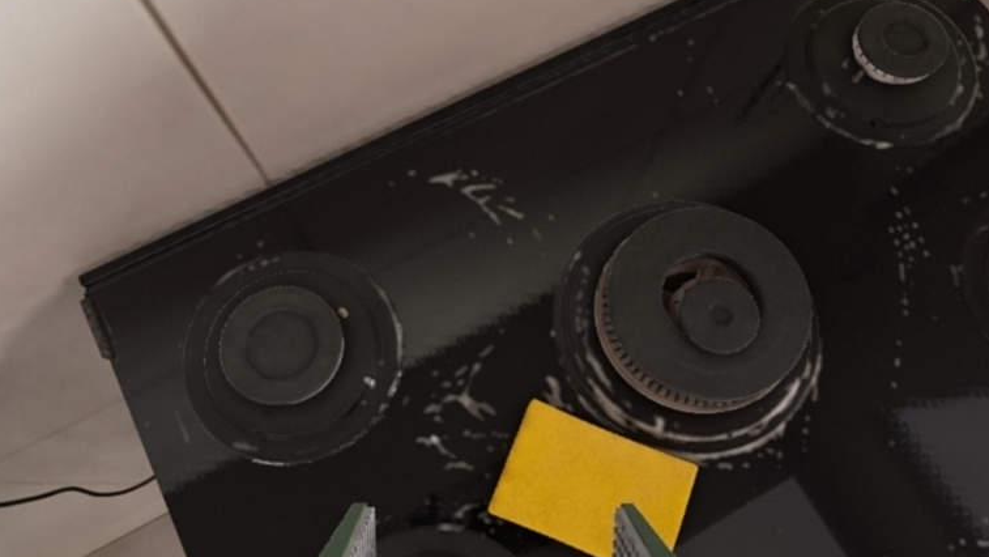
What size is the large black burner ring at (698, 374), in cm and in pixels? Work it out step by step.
Physical size ≈ 13.9 cm
Edges: (607, 304), (811, 304)
Size in the image = 811 - 607 = 204 px
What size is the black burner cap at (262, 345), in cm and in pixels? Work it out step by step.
Physical size ≈ 8.3 cm
Edges: (219, 345), (341, 345)
Size in the image = 341 - 219 = 122 px
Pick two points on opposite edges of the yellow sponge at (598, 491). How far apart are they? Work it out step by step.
Physical size ≈ 11.8 cm
Edges: (509, 455), (680, 525)
Size in the image = √((680 - 509)² + (525 - 455)²) = 185 px
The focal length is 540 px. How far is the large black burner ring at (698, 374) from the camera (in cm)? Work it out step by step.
Depth = focal length × physical size / size in the image = 540 × 13.9 / 204 = 36.8 cm
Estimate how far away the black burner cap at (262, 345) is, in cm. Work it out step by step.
Depth = focal length × physical size / size in the image = 540 × 8.3 / 122 = 36.7 cm
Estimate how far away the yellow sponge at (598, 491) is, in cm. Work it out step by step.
Depth = focal length × physical size / size in the image = 540 × 11.8 / 185 = 34.4 cm
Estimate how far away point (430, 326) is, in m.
0.399
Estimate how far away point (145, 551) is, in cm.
120.8
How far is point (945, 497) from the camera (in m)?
0.372
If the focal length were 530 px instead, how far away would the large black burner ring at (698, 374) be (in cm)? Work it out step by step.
Depth = focal length × physical size / size in the image = 530 × 13.9 / 204 = 36.1 cm
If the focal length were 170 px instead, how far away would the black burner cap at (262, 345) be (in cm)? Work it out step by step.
Depth = focal length × physical size / size in the image = 170 × 8.3 / 122 = 11.6 cm
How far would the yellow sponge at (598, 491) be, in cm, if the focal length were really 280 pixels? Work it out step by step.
Depth = focal length × physical size / size in the image = 280 × 11.8 / 185 = 17.9 cm
